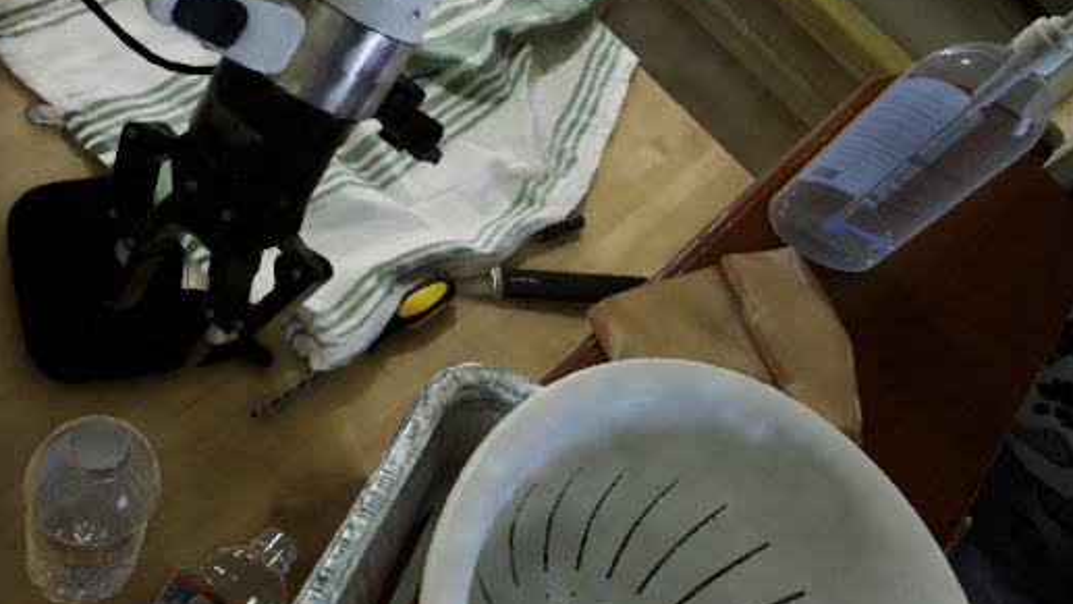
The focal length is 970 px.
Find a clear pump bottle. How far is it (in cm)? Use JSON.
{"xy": [908, 167], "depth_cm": 65.7}
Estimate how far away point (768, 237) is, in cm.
75.2
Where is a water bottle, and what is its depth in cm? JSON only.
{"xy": [90, 538], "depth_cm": 47.5}
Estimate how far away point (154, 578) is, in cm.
61.8
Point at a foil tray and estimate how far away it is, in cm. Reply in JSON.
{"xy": [387, 513], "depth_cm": 46.8}
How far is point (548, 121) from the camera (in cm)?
95.5
